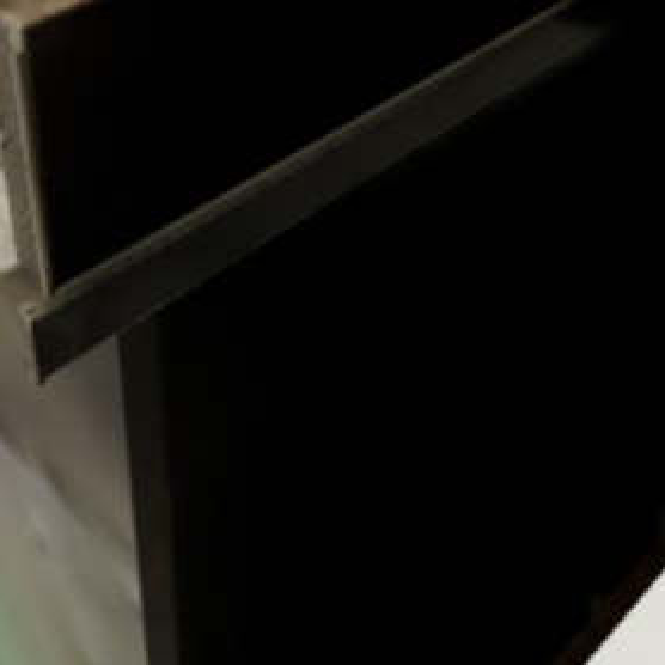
How much is the distance from the surface at [606, 620] to the surface at [10, 307]? Use a full sentence. The distance of the surface at [606, 620] from the surface at [10, 307] is about 106.0 cm.
Give the depth of the surface at [362, 489] relative to the camera. Use a full sentence. The camera's distance to the surface at [362, 489] comes out to 53.4 cm.
The surface at [491, 606] is less than 110 cm from camera, true? Yes
From this vantage point, how far off is the surface at [163, 166]? Use a full sentence. The camera's distance to the surface at [163, 166] comes out to 29.8 cm.
i need the depth for the surface at [10, 307]
Use a full sentence. The depth of the surface at [10, 307] is 29.2 cm.
Give me the range from the camera to the surface at [606, 620]. Use a full sentence. From where the picture was taken, the surface at [606, 620] is about 123.6 cm away.
Is the surface at [233, 1] nearer than 44 cm to the camera or not? Yes
